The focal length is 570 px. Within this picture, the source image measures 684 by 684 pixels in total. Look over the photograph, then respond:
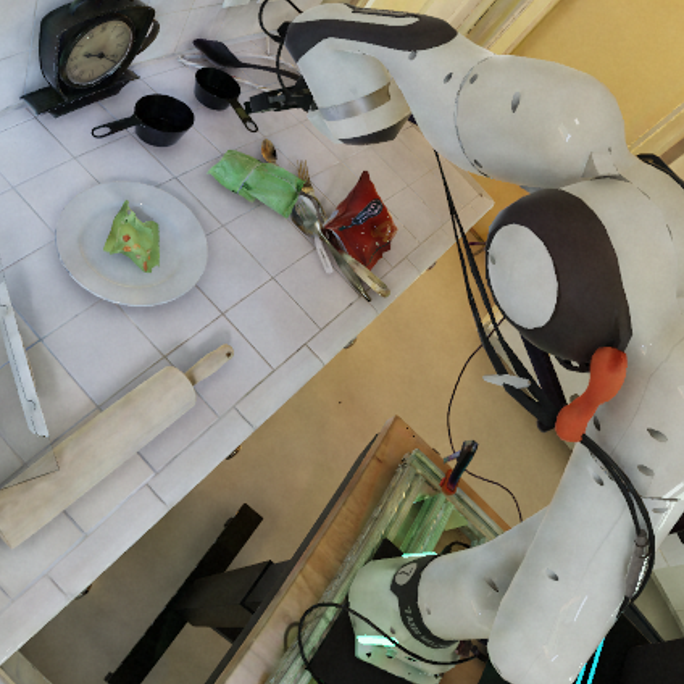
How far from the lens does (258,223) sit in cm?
87.2

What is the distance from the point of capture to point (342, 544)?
81.0 centimetres

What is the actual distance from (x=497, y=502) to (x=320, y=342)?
1619mm

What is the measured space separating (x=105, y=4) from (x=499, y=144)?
0.625 metres

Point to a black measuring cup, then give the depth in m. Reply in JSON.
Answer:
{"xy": [207, 84], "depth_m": 0.969}

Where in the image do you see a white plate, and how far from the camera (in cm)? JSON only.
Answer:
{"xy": [107, 271], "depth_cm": 68.6}

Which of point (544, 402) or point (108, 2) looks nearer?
point (544, 402)

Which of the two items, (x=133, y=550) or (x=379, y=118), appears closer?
(x=379, y=118)

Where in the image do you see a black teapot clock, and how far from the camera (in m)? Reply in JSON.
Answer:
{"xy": [83, 62], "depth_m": 0.712}

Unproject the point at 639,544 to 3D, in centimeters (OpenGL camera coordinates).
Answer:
(22.7, -13.8, -36.4)

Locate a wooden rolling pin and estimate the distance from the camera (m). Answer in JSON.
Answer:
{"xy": [95, 449], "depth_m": 0.534}

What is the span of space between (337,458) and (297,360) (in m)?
1.120

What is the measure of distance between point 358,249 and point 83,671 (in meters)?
1.215

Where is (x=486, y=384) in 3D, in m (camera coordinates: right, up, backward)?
(0.633, -0.173, -2.418)

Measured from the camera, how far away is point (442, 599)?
0.591 metres

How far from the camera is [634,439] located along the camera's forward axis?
0.349m

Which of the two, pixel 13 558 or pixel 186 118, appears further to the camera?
pixel 186 118

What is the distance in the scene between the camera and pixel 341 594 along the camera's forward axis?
2.396 feet

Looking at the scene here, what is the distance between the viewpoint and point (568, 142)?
1.174 ft

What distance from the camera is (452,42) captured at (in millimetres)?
447

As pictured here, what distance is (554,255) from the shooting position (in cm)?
31.8
